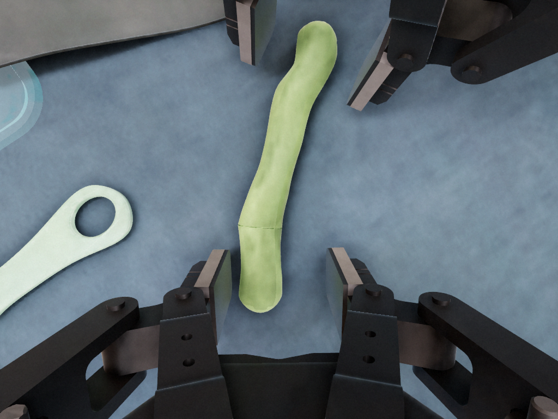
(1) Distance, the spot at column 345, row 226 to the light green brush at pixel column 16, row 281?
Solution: 14.8 cm
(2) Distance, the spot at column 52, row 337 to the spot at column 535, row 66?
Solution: 21.5 cm
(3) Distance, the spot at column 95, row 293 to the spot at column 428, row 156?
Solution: 16.5 cm
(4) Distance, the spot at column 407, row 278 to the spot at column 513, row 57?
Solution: 10.1 cm
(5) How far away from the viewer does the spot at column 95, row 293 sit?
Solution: 16.5 cm
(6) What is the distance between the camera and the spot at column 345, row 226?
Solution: 16.6 cm
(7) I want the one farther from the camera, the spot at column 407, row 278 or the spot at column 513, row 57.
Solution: The spot at column 407, row 278
